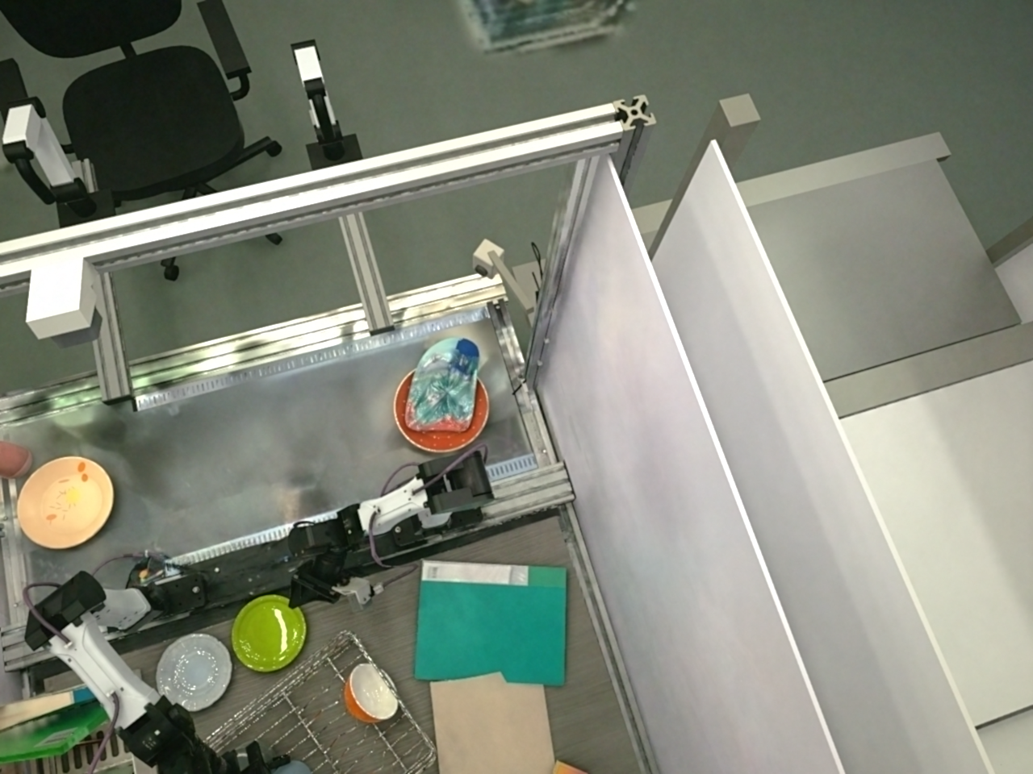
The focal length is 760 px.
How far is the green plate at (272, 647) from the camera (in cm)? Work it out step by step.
Actual size ≈ 15.0 cm
Edge pixels: (243, 608), (293, 658)
Size in pixels = sqrt((293 - 243)^2 + (658 - 608)^2) = 71 px
Depth = focal length * actual size / size in pixels = 760 * 15.0 / 71 = 160.6 cm
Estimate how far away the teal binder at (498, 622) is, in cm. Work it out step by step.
Actual size ≈ 31.5 cm
Edge pixels: (418, 619), (564, 626)
Size in pixels = sqrt((564 - 418)^2 + (626 - 619)^2) = 146 px
Depth = focal length * actual size / size in pixels = 760 * 31.5 / 146 = 164.0 cm
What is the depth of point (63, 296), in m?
0.753
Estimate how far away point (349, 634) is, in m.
1.617
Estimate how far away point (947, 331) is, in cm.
190.0
